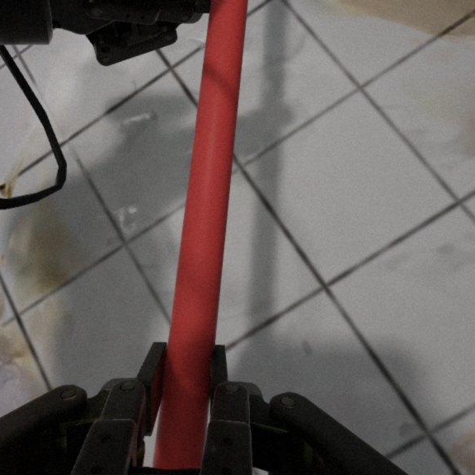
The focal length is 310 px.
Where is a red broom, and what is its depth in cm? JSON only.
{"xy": [195, 263], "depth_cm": 14.6}
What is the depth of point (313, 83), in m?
0.34
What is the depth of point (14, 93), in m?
0.40
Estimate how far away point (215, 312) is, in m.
0.15
